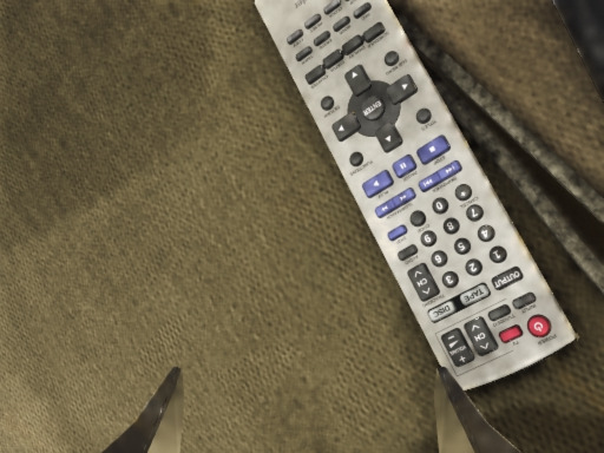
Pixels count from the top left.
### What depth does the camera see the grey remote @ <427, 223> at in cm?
26.1 cm.

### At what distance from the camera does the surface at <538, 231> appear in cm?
25.5 cm.

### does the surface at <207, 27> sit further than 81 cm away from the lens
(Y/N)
N.

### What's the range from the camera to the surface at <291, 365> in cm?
30.3 cm.

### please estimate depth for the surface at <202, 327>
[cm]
32.9 cm.

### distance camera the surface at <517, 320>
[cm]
24.5 cm.

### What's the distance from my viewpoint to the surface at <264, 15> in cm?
29.7 cm.

